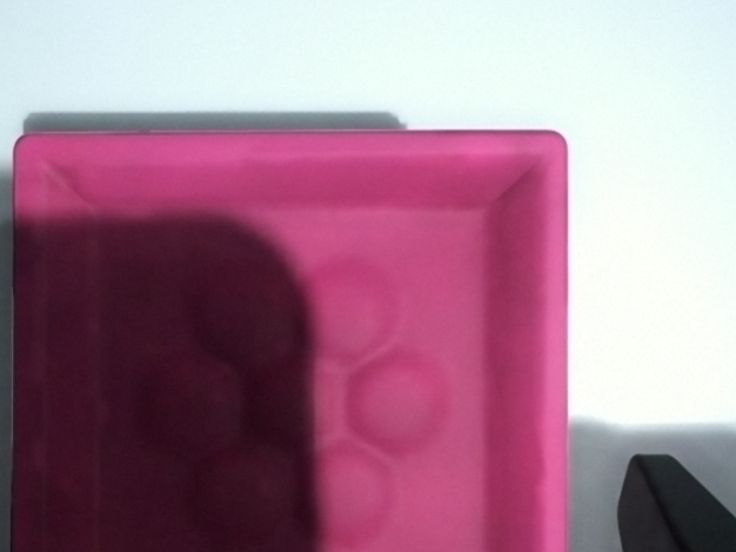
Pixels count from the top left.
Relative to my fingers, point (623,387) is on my right.
